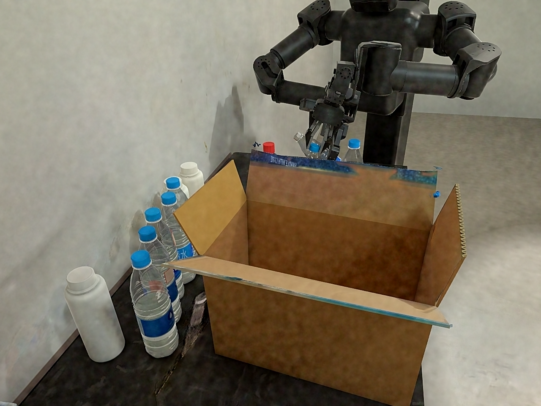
Euclidean the big brown cardboard box seen at [303, 295]–the white bottle seen at [97, 310]: 40 cm.
the standing water bottle seen at [156, 294] → the spot at pixel [435, 253] length: 45 cm.
nearer item, the standing water bottle seen at [156, 294] vs the spot at pixel [389, 305]: The spot at pixel [389, 305].
the big brown cardboard box seen at [303, 295] distance from lens: 45 cm.
real distance the spot at pixel [384, 55] to the spot at pixel [236, 214]: 53 cm.
straight-line distance the spot at pixel [382, 24] to the spot at pixel [426, 41]: 15 cm.
the white bottle seen at [97, 310] camera range: 66 cm.
